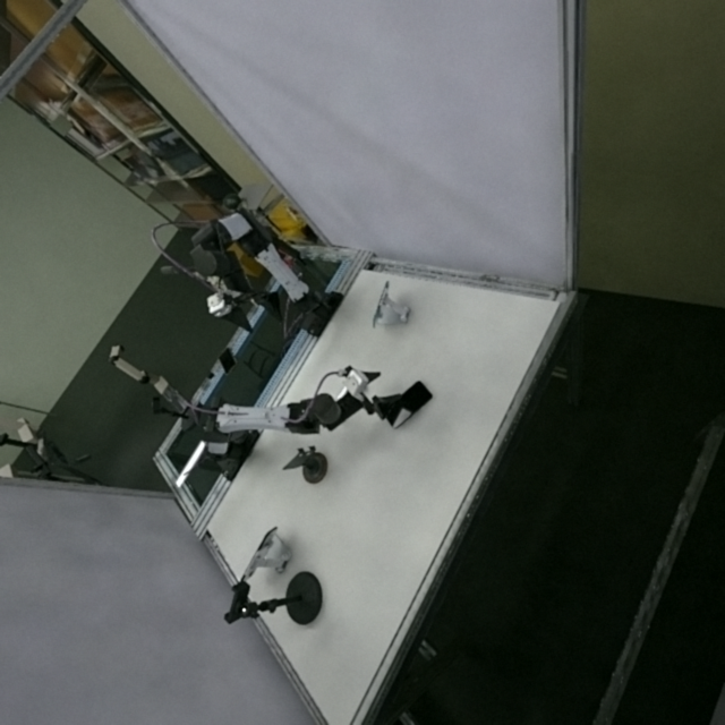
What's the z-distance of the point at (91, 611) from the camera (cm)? The point at (91, 611) sits about 70.4 centimetres away.
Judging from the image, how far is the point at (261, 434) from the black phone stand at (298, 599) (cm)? roughly 55.4 centimetres
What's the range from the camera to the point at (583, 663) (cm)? It's roughly 117.6 centimetres from the lens.
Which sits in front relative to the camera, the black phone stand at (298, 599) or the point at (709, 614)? I'd say the black phone stand at (298, 599).
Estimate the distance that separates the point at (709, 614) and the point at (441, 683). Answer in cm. roughly 101.4 centimetres
